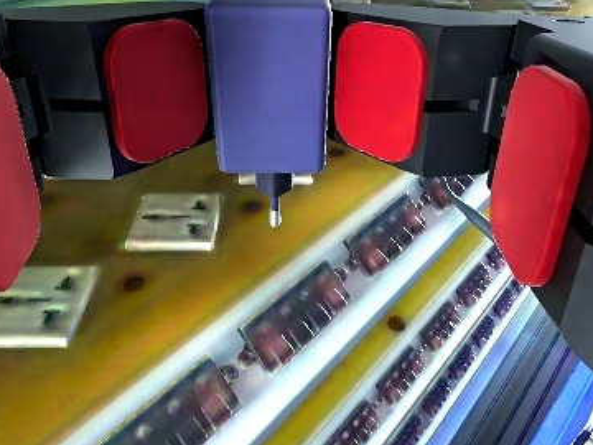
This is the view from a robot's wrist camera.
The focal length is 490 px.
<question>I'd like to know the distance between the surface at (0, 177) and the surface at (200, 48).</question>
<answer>approx. 67mm</answer>
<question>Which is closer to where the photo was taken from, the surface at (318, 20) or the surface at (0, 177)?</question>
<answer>the surface at (0, 177)</answer>
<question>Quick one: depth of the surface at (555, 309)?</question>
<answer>approx. 75mm</answer>
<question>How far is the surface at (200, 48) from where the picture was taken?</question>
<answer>approx. 128mm</answer>
